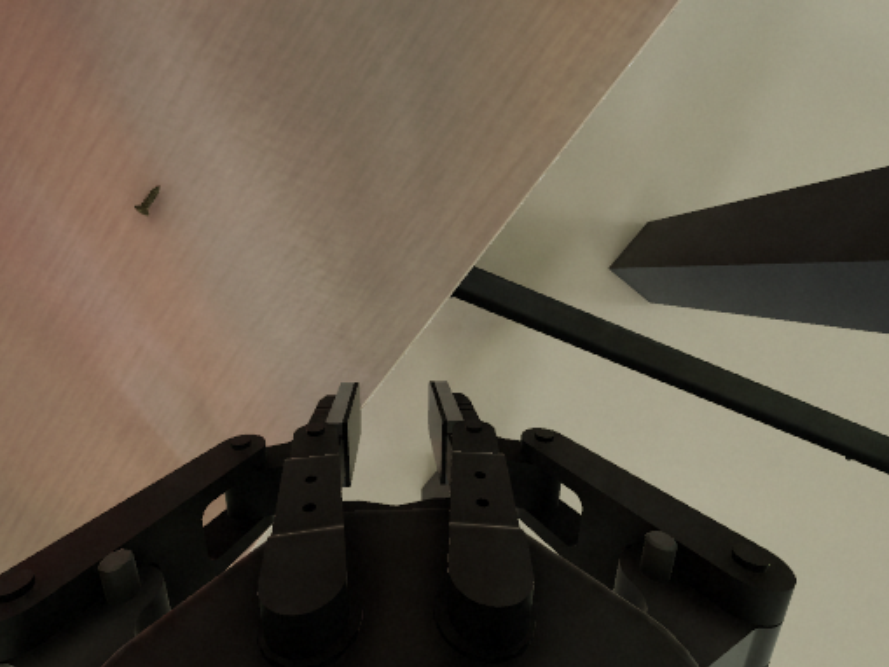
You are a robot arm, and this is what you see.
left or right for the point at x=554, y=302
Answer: right
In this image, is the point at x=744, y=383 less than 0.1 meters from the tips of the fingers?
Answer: no
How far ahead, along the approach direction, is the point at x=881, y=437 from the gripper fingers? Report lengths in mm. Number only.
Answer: 88
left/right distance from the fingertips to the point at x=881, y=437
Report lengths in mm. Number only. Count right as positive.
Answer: +325
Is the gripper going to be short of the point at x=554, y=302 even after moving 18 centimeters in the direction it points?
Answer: no
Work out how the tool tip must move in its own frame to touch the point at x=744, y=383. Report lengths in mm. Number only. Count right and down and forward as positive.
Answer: [+232, +32, +101]
